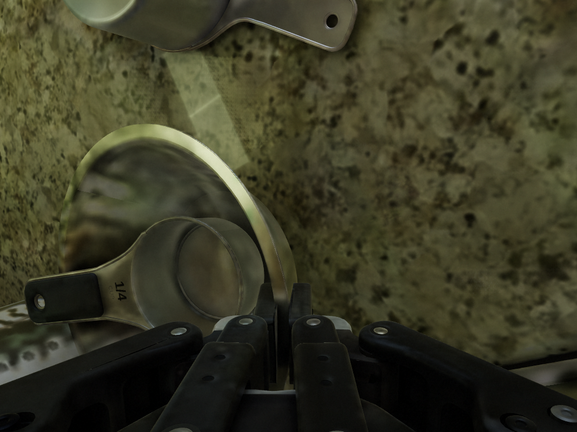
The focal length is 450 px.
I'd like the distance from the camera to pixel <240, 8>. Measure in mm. approx. 222 mm
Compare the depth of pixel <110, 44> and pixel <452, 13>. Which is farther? pixel <110, 44>
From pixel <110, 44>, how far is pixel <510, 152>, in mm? approx. 234 mm
